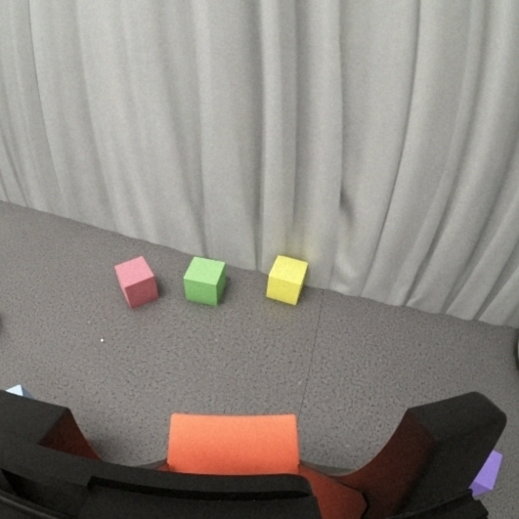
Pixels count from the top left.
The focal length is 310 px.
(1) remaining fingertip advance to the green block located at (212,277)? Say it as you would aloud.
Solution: Fourteen inches.
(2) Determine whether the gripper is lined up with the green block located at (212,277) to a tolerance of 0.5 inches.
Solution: No.
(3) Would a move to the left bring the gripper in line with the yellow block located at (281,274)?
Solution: No.
